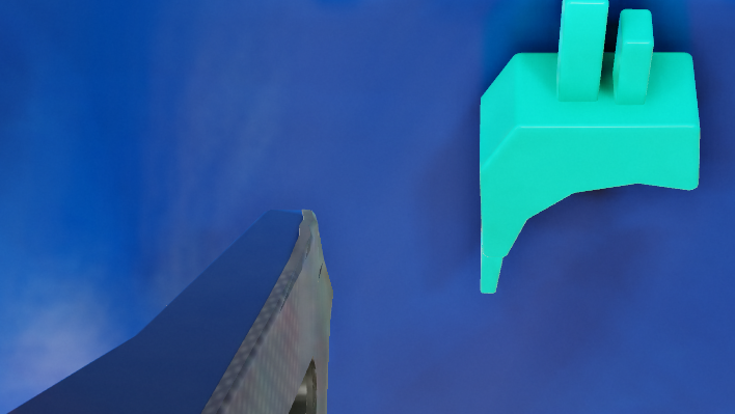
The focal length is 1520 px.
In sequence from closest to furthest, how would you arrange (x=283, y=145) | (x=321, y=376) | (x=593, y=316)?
(x=321, y=376) → (x=283, y=145) → (x=593, y=316)

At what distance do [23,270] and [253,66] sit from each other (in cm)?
4.6

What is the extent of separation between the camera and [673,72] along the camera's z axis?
0.462 ft

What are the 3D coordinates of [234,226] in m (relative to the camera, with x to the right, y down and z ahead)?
(-0.015, 0.002, 0.169)

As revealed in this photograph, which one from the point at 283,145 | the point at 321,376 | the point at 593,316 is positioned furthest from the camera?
the point at 593,316

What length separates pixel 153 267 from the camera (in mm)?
176

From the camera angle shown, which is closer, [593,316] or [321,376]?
[321,376]

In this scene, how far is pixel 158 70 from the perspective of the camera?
0.150m

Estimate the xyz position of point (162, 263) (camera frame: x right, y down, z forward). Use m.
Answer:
(-0.023, 0.006, 0.175)

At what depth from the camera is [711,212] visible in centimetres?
16.3

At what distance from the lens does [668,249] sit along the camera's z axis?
0.168 m

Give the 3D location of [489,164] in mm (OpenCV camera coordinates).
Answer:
(11, -4, 142)

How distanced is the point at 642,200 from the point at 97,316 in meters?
0.067

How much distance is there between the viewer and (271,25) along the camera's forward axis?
0.144m

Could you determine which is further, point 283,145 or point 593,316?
point 593,316

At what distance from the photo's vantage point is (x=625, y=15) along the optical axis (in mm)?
134

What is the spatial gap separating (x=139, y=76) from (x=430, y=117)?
29 millimetres

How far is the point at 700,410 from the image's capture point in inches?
7.69

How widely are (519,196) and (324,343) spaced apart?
24 mm

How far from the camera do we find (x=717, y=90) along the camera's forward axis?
147mm

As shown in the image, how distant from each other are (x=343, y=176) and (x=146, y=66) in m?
0.025

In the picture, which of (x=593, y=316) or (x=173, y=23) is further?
(x=593, y=316)
